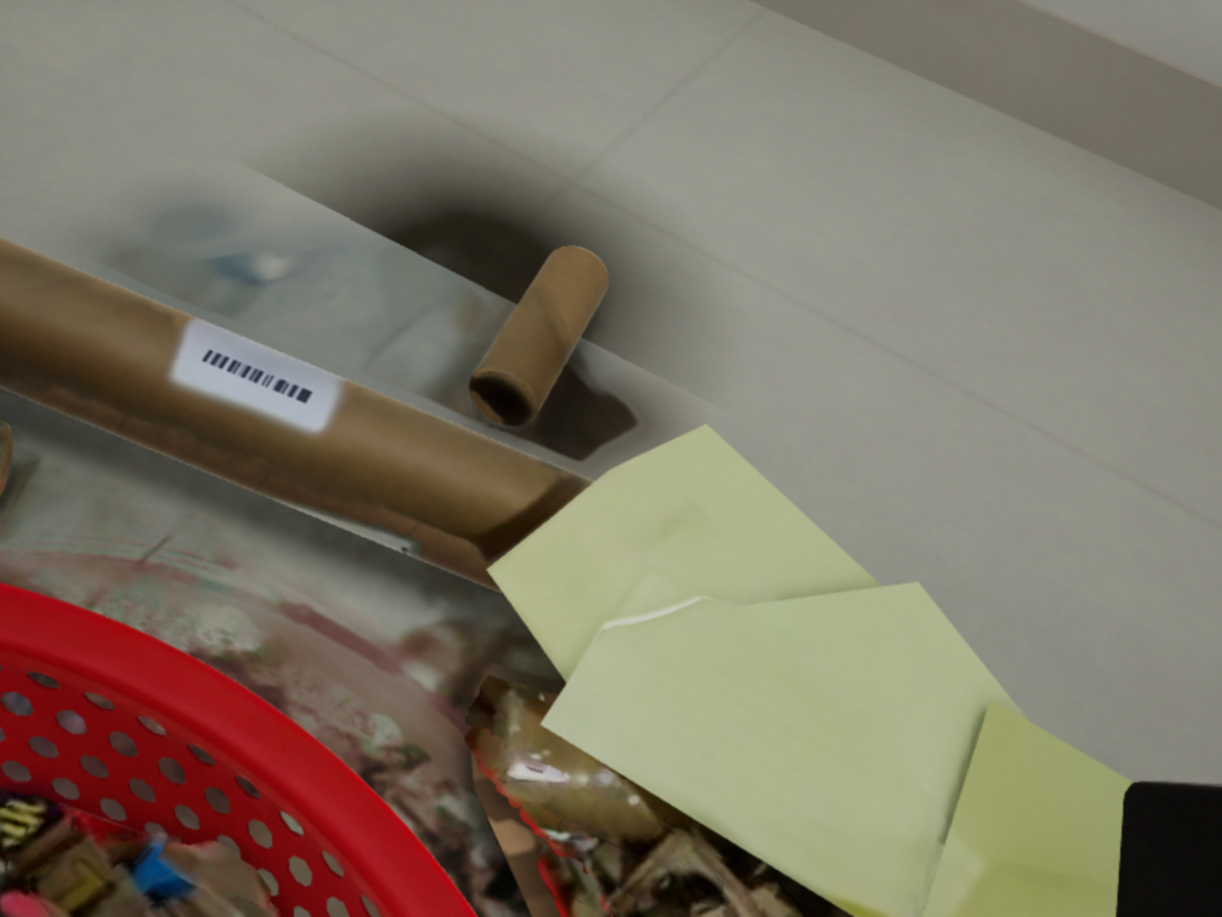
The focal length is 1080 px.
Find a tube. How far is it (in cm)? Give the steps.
Position in the image: (566, 278)
Endpoints: (510, 318), (571, 353)
Apparent size = sqrt((571 - 510)**2 + (353 - 318)**2) = 70 px
Physical size ~ 4.8 cm
Distance from the camera = focal length * physical size / apparent size = 1080 * 4.8 / 70 = 74.1 cm
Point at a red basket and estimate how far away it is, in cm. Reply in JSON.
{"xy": [258, 752], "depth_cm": 34.2}
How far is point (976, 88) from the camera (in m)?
1.185
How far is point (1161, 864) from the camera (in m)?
0.081
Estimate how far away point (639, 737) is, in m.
0.495
